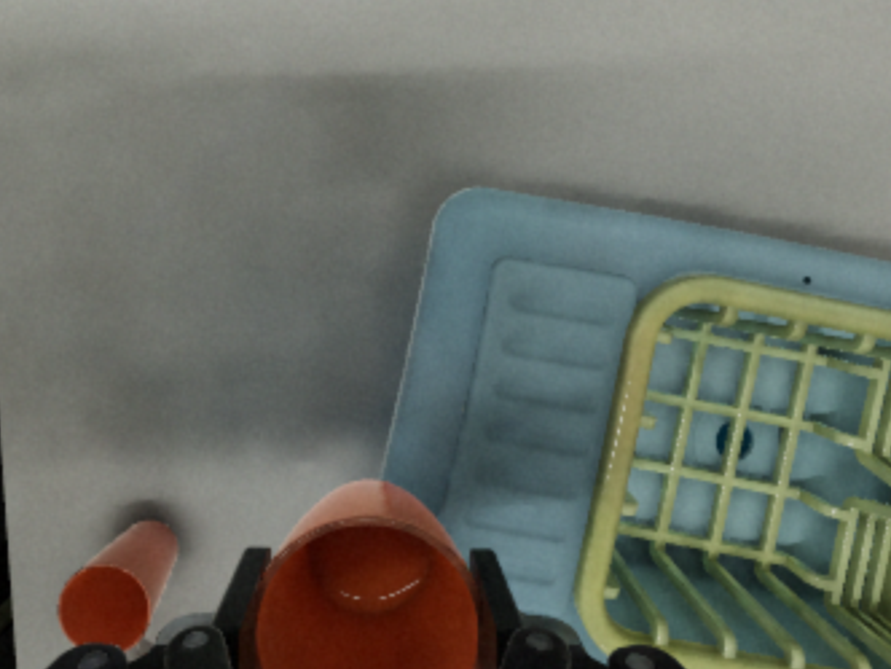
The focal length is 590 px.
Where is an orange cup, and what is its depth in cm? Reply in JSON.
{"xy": [385, 656], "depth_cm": 16.8}
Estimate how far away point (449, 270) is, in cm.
21.1
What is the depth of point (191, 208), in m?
0.311
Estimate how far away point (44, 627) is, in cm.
31.3
